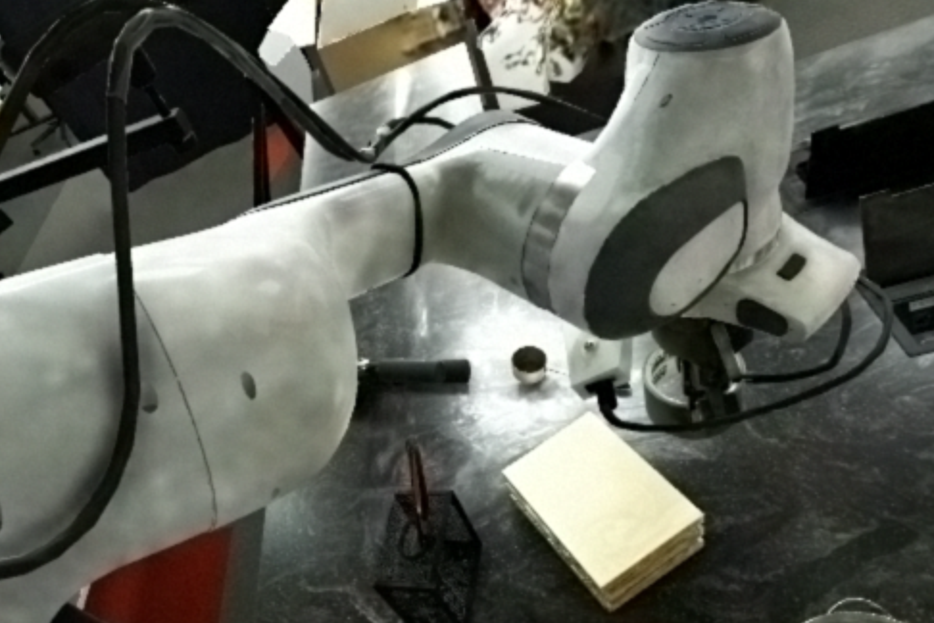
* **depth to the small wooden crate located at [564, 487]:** 636 millimeters
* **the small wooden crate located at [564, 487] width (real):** 165 millimeters
